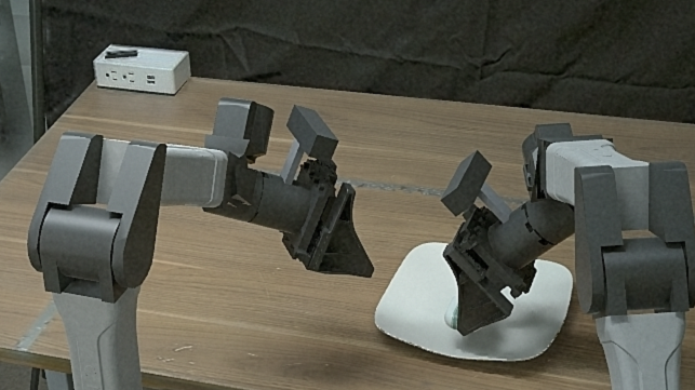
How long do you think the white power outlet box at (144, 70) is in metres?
I'd guess 0.16m.

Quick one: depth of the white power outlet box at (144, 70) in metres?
It's 2.15m away.

